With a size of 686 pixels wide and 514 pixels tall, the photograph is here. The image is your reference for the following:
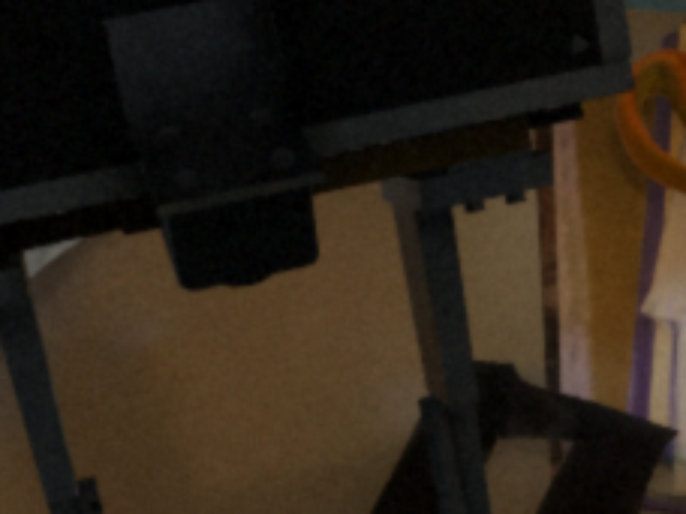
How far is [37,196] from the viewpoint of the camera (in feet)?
0.92

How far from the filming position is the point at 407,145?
297mm

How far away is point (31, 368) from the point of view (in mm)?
295

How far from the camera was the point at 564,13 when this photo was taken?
0.973 feet

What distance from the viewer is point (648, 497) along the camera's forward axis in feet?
1.60

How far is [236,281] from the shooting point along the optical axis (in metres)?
0.26

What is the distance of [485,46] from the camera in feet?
0.96

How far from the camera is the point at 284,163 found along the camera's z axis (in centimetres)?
25.9
